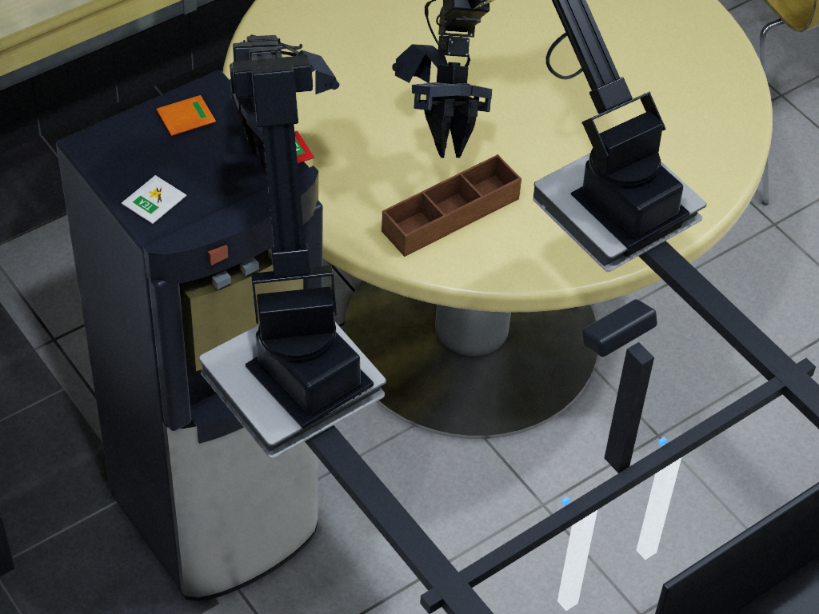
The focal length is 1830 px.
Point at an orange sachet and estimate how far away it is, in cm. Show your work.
Location: (197, 113)
Edge pixels: (163, 122), (208, 108)
Apparent size = √((208 − 163)² + (122 − 108)²) = 47 px
Real size ≈ 7.5 cm
Depth = focal length × real size ÷ apparent size = 1830 × 7.5 ÷ 47 = 292.0 cm
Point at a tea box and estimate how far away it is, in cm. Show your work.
Location: (501, 185)
Edge pixels: (386, 237), (515, 172)
Apparent size = √((515 − 386)² + (237 − 172)²) = 144 px
Real size ≈ 25.3 cm
Depth = focal length × real size ÷ apparent size = 1830 × 25.3 ÷ 144 = 321.5 cm
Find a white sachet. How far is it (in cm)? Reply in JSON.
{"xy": [157, 189], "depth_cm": 275.9}
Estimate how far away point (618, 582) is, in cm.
350.4
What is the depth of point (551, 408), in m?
3.745
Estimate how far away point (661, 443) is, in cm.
247.8
